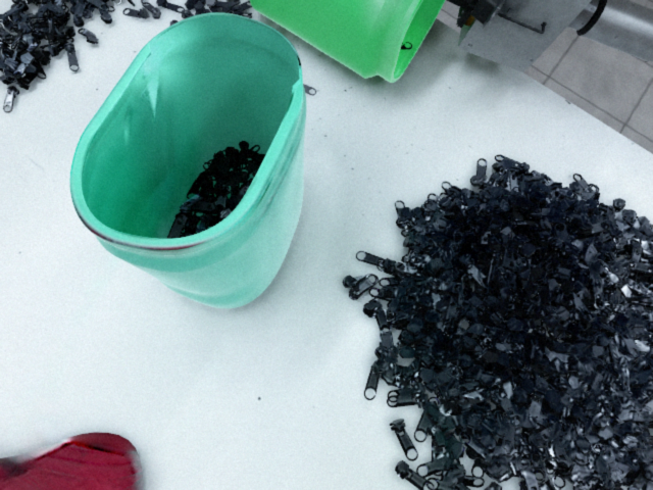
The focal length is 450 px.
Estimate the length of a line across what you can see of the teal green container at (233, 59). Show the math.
True span ≈ 18.5 cm
Opposite edges: (139, 269), (281, 33)
Span in pixels = √((281 − 139)² + (269 − 33)²) = 275 px
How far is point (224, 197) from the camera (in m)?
0.426
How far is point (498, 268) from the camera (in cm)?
41.9
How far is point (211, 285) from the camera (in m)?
0.323
